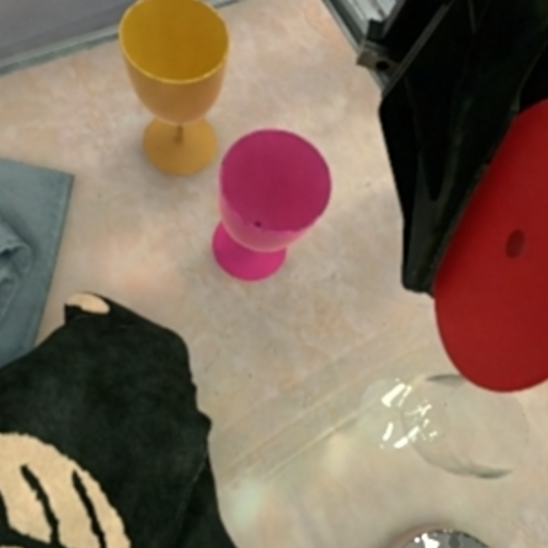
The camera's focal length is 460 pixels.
[request] How wide does the hand have to open to take the pink wine glass near (x=260, y=207)? In m, please. Number only.
[reply] 0.080
